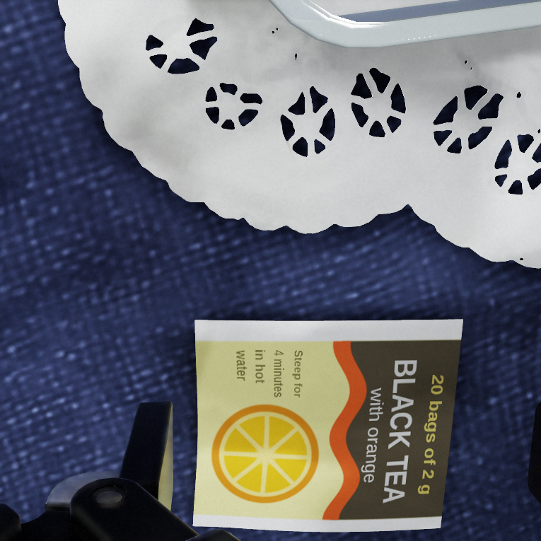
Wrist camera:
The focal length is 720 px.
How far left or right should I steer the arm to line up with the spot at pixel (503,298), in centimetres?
3.8 cm right
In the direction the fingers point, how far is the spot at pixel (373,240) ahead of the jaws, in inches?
about 0.4 in
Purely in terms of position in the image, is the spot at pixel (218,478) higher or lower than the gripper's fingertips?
lower
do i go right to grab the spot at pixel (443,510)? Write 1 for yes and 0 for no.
1
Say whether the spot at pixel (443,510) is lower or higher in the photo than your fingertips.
lower
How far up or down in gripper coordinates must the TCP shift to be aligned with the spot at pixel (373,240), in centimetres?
4.2 cm up
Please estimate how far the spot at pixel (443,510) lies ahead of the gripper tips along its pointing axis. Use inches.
about 0.4 in
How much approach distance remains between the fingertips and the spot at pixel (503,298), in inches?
about 0.3 in
